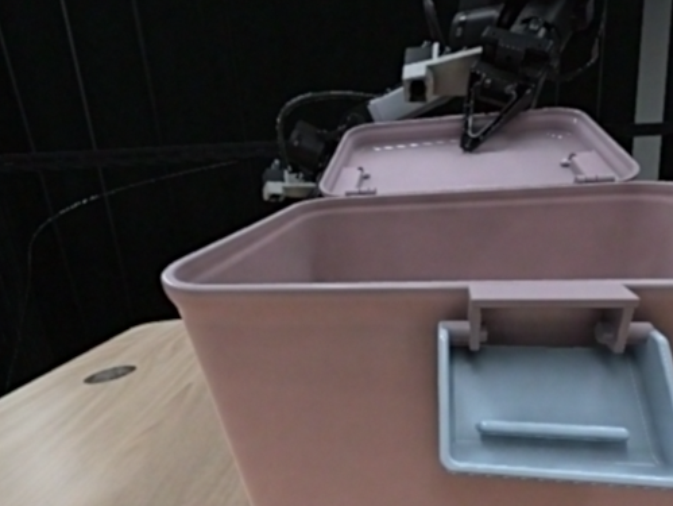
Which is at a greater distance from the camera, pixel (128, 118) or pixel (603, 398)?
Looks like pixel (128, 118).

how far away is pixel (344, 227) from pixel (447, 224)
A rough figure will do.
It's about 7 cm.

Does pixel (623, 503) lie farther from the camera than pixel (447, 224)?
No.

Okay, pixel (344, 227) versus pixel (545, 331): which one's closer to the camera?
Pixel (545, 331) is nearer the lens.

